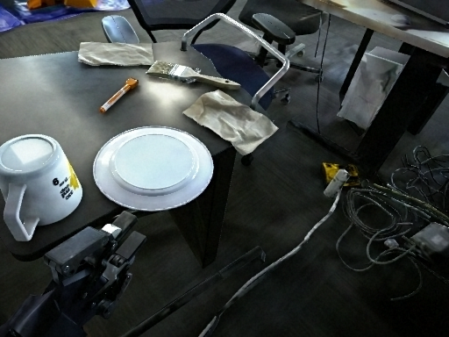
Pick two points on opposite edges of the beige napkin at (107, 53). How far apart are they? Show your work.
True size ≈ 16.4 cm
Edges: (78, 53), (152, 53)
Size in pixels = 152 − 78 = 74 px
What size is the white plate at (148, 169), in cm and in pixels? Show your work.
True size ≈ 18.9 cm
Edges: (92, 168), (213, 168)
Size in pixels = 213 − 92 = 121 px
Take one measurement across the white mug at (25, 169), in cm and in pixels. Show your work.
True size ≈ 11.8 cm
Edges: (10, 139), (52, 222)
Size in pixels = √((52 − 10)² + (222 − 139)²) = 93 px
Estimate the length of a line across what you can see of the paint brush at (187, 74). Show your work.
True size ≈ 20.3 cm
Edges: (150, 67), (240, 84)
Size in pixels = √((240 − 150)² + (84 − 67)²) = 92 px
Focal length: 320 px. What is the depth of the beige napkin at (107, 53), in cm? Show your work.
Distance from the camera = focal length × true size ÷ size in pixels = 320 × 16.4 ÷ 74 = 70.9 cm
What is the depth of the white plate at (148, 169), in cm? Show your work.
Distance from the camera = focal length × true size ÷ size in pixels = 320 × 18.9 ÷ 121 = 50.0 cm
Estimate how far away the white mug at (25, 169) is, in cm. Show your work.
Distance from the camera = focal length × true size ÷ size in pixels = 320 × 11.8 ÷ 93 = 40.6 cm
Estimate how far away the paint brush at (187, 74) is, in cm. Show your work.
Distance from the camera = focal length × true size ÷ size in pixels = 320 × 20.3 ÷ 92 = 70.6 cm
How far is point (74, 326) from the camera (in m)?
0.321
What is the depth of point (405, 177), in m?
1.622
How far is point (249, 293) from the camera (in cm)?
111.9
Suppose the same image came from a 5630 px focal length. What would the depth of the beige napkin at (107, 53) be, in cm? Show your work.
Distance from the camera = focal length × true size ÷ size in pixels = 5630 × 16.4 ÷ 74 = 1247.7 cm
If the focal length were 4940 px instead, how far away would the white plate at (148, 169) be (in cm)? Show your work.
Distance from the camera = focal length × true size ÷ size in pixels = 4940 × 18.9 ÷ 121 = 771.6 cm
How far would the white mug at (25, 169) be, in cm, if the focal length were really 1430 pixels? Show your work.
Distance from the camera = focal length × true size ÷ size in pixels = 1430 × 11.8 ÷ 93 = 181.4 cm
